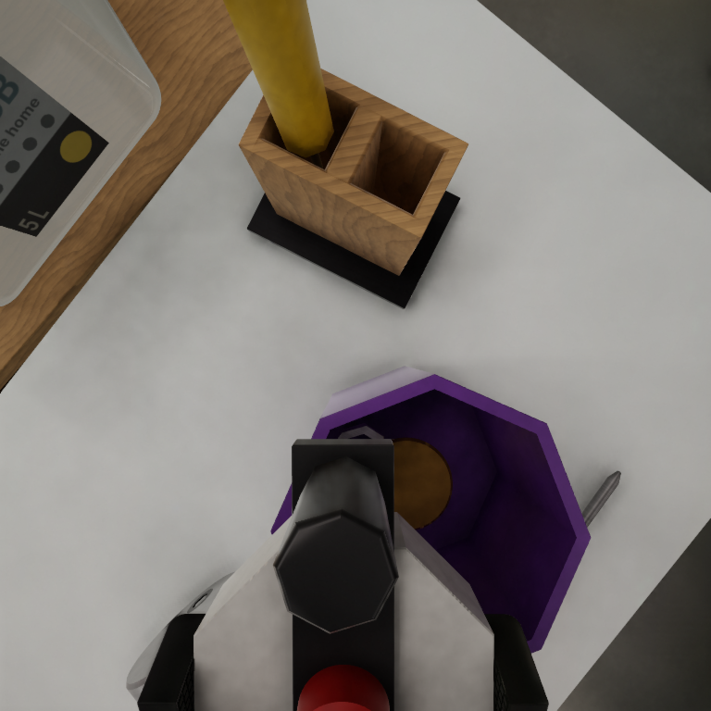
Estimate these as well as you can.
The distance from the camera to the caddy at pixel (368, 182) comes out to 16.5 cm.
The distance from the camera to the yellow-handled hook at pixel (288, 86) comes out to 10.6 cm.
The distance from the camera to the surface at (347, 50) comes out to 20.1 cm.
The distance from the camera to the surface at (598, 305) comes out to 20.2 cm.
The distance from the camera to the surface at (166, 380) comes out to 20.2 cm.
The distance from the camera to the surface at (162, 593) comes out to 20.2 cm.
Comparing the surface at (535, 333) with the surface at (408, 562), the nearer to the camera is the surface at (408, 562).
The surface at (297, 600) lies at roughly 5.5 cm from the camera.
